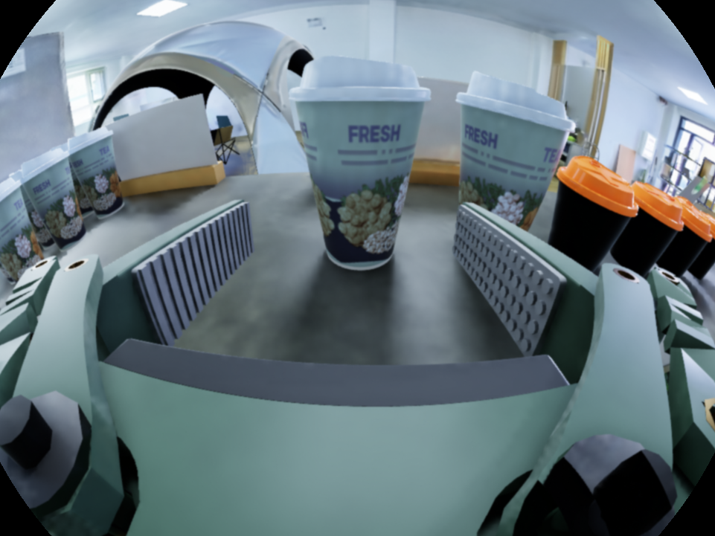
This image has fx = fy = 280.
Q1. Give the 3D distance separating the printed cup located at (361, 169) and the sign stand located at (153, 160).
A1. 426 mm

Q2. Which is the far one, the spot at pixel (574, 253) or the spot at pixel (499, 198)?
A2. the spot at pixel (574, 253)

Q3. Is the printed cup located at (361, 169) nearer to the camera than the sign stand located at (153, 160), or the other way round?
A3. the printed cup

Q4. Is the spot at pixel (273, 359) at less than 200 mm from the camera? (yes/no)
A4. yes

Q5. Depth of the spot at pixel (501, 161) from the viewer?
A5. 156 mm

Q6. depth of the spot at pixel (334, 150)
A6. 151 mm

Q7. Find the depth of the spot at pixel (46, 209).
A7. 201 mm

